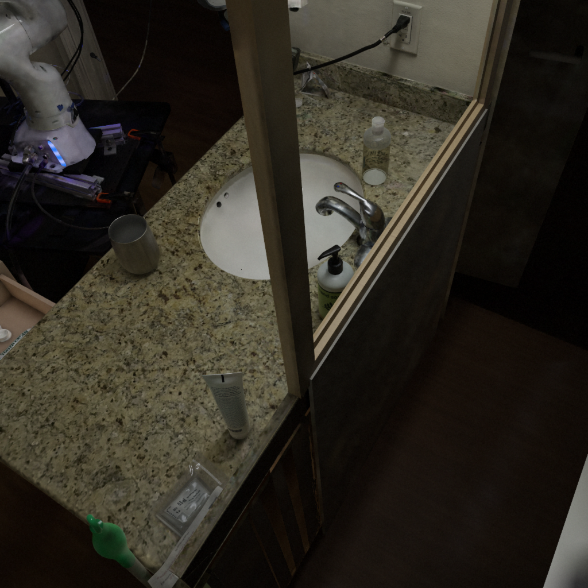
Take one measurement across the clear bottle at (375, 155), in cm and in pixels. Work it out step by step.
Physical size ≈ 5.7 cm
Endpoints: (362, 155), (389, 156)
Size in pixels = √((389 - 362)² + (156 - 155)²) = 27 px
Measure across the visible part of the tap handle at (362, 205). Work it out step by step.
Physical size ≈ 11.6 cm
Endpoints: (344, 183), (381, 227)
Size in pixels = √((381 - 344)² + (227 - 183)²) = 57 px
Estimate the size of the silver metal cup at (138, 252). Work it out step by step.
Physical size ≈ 12.4 cm
Endpoints: (120, 216), (148, 272)
Size in pixels = √((148 - 120)² + (272 - 216)²) = 63 px
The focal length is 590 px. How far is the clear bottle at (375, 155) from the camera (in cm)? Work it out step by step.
Distance from the camera = focal length · physical size / size in pixels = 590 · 5.7 / 27 = 124.6 cm
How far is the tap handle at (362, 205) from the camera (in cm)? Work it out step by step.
Distance from the camera = focal length · physical size / size in pixels = 590 · 11.6 / 57 = 120.1 cm
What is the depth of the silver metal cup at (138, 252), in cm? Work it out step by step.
Distance from the camera = focal length · physical size / size in pixels = 590 · 12.4 / 63 = 116.1 cm
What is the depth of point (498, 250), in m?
2.038
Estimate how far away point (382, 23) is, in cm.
138.2
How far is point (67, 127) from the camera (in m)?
1.477
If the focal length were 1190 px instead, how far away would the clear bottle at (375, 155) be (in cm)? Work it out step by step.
Distance from the camera = focal length · physical size / size in pixels = 1190 · 5.7 / 27 = 251.2 cm
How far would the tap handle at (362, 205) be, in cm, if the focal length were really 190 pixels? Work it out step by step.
Distance from the camera = focal length · physical size / size in pixels = 190 · 11.6 / 57 = 38.7 cm
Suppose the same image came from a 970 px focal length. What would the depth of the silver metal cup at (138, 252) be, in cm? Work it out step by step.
Distance from the camera = focal length · physical size / size in pixels = 970 · 12.4 / 63 = 190.9 cm
